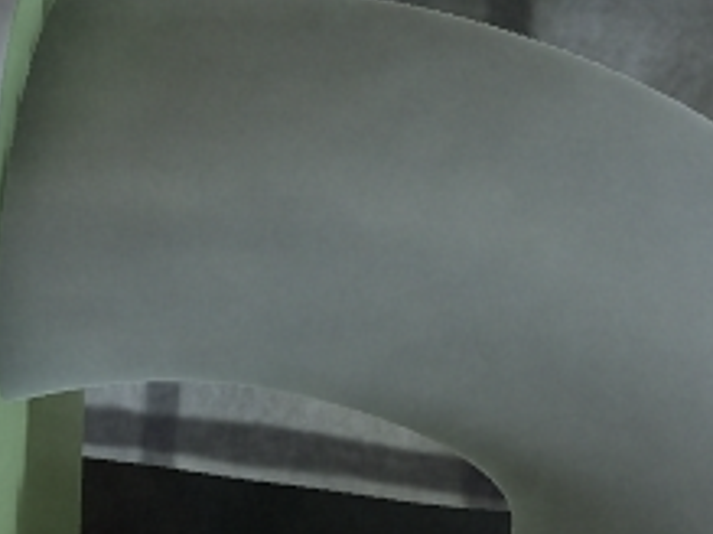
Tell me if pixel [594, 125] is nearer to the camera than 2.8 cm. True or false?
False

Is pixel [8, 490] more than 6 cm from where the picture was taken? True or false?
True

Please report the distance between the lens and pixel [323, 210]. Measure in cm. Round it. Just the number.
7

